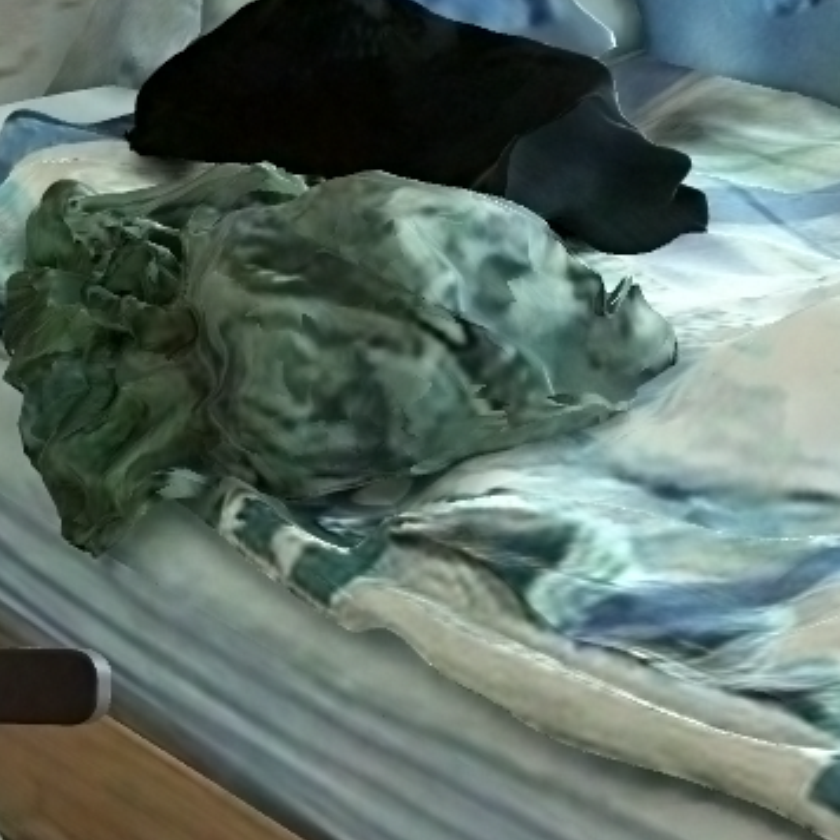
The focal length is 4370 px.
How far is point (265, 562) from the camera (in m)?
2.462
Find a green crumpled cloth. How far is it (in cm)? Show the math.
Location: (506, 350)
Opposite edges: (12, 385), (566, 245)
Apparent span = √((566 − 12)² + (385 − 245)²) = 571 px
Real span ≈ 34.6 cm
Distance from the camera = focal length × real span ÷ apparent span = 4370 × 34.6 ÷ 571 = 264.8 cm
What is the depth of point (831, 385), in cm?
249.5
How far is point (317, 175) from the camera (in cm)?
302.0
